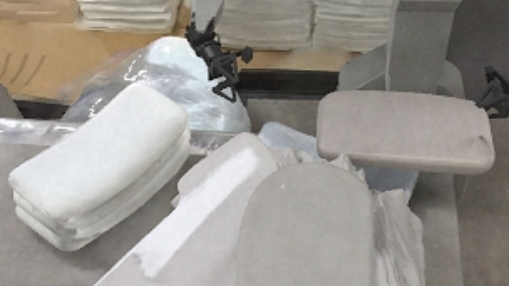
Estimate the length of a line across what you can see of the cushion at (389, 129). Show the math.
Real span ≈ 44.0 cm
Edge pixels: (316, 124), (492, 137)
Span in the image = sqrt((492 - 316)^2 + (137 - 124)^2) = 176 px
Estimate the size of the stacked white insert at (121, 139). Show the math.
Real span ≈ 45.3 cm
Edge pixels: (33, 205), (174, 102)
Span in the image = sqrt((174 - 33)^2 + (205 - 102)^2) = 175 px
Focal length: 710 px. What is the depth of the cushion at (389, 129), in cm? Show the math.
Distance from the camera = focal length * real span / span in the image = 710 * 44.0 / 176 = 177.5 cm
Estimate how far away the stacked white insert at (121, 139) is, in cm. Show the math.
Distance from the camera = focal length * real span / span in the image = 710 * 45.3 / 175 = 183.8 cm
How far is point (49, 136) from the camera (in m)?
2.038
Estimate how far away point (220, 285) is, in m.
1.318
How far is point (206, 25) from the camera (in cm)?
196.9
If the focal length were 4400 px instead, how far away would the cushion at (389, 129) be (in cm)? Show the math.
Distance from the camera = focal length * real span / span in the image = 4400 * 44.0 / 176 = 1100.0 cm
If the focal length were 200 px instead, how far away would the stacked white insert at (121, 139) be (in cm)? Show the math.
Distance from the camera = focal length * real span / span in the image = 200 * 45.3 / 175 = 51.8 cm
